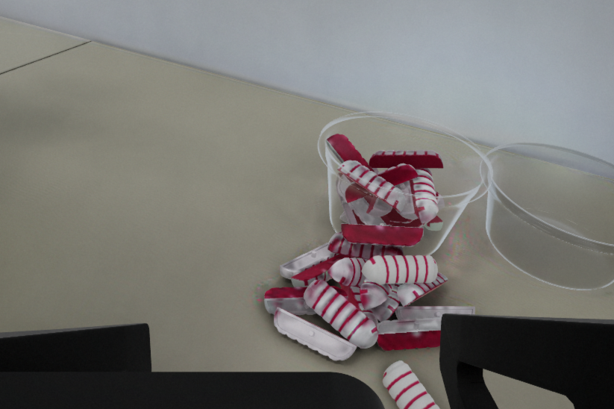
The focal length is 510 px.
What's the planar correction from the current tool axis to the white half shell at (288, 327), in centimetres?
left by 1.0 centimeters, then down by 7.0 centimeters

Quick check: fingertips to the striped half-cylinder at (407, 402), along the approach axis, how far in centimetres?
about 13.1 centimeters

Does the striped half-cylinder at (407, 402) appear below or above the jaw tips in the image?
below

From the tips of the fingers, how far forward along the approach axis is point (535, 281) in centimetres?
about 24.6 centimeters

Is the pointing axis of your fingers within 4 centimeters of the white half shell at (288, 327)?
no

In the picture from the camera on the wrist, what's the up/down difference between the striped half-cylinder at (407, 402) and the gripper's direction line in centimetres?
down by 9.5 centimeters

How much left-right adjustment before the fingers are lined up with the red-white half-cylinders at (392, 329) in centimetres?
right by 5.3 centimeters

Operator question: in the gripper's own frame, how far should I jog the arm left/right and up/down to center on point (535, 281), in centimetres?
right by 17.1 centimeters, then down by 6.8 centimeters

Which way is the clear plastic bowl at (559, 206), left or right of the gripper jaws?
right

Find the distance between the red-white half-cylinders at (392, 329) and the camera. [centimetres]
about 31.0 centimeters

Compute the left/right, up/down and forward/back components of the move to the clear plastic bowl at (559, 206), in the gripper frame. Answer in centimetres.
right by 22.5 centimeters, then down by 2.6 centimeters, then forward by 32.8 centimeters

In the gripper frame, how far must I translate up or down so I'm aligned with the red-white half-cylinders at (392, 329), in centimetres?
down by 7.3 centimeters

